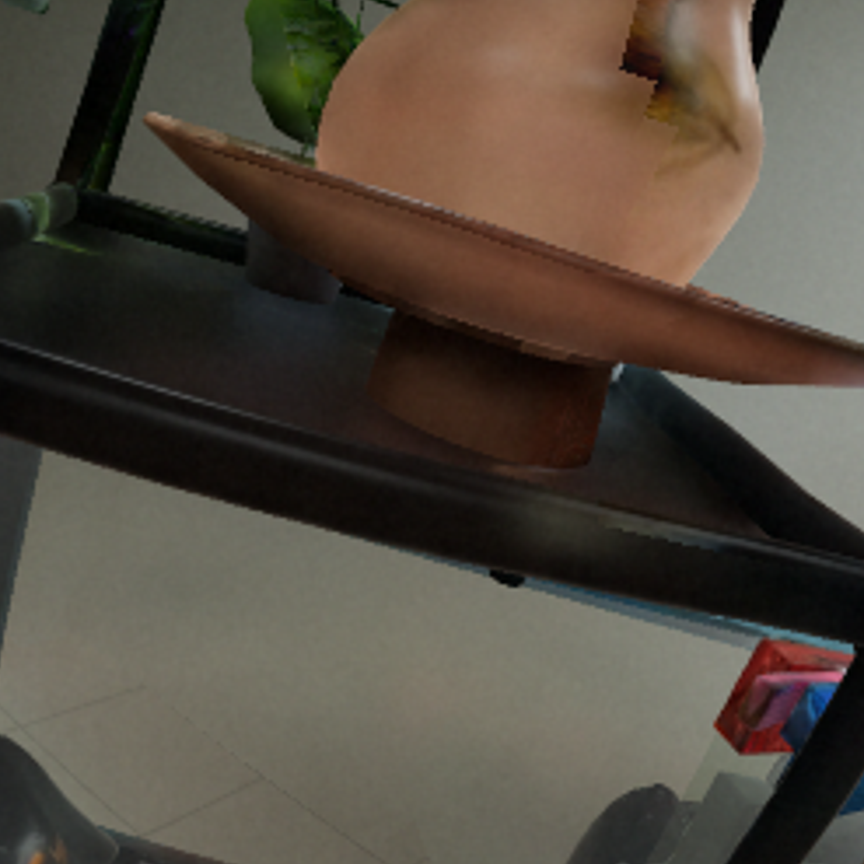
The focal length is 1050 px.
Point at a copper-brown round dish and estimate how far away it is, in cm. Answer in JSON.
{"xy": [414, 243], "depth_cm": 21.9}
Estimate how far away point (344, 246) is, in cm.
24.0
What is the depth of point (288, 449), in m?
0.213
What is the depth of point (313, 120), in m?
0.418
